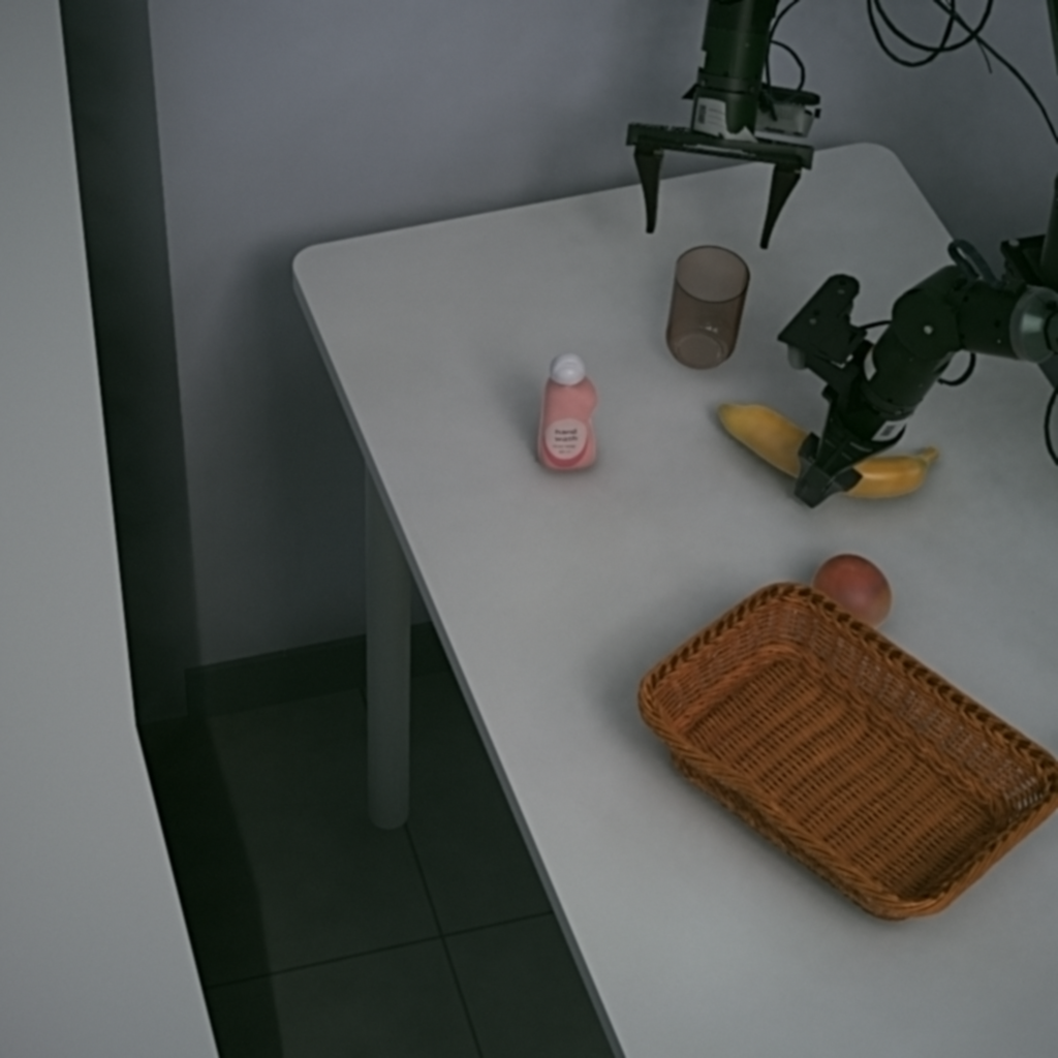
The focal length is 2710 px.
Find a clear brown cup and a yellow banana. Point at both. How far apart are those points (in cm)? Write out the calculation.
Clear brown cup: at (701, 294), depth: about 236.6 cm
Yellow banana: at (778, 442), depth: about 228.3 cm
Gap in the image plane: about 14.4 cm
Depth gap = 236.6 - 228.3 = 8.3 cm
Total distance = sqrt(gap in the image plane^2 + depth gap^2) = sqrt(14.4^2 + 8.3^2) = 16.6 cm
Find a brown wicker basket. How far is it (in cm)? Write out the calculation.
Location: (912, 758)
Opposite edges: (690, 637), (997, 861)
Size in the image = sqrt((997 - 690)^2 + (861 - 637)^2) = 380 px
Physical size: about 29.4 cm
Distance from the camera = focal length * physical size / size in the image = 2710 * 29.4 / 380 = 209.7 cm
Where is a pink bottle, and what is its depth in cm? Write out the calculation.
Location: (569, 439)
Opposite edges: (541, 410), (592, 412)
Size in the image = sqrt((592 - 541)^2 + (412 - 410)^2) = 51 px
Physical size: about 4.3 cm
Distance from the camera = focal length * physical size / size in the image = 2710 * 4.3 / 51 = 228.5 cm
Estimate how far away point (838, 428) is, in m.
2.206
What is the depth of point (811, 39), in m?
2.621
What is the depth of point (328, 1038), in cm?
278.2
